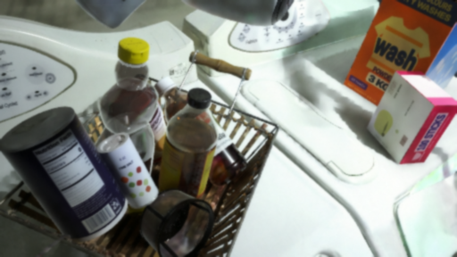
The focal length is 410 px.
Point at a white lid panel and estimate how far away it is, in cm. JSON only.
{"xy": [278, 108], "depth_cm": 84.1}
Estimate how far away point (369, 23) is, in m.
1.232
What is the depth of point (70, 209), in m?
0.449
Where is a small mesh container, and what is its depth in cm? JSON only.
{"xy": [176, 236], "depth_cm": 56.4}
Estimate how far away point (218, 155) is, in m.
0.611
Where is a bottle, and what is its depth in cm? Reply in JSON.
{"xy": [187, 135], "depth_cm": 51.3}
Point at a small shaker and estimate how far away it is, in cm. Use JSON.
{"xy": [135, 173], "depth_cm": 49.1}
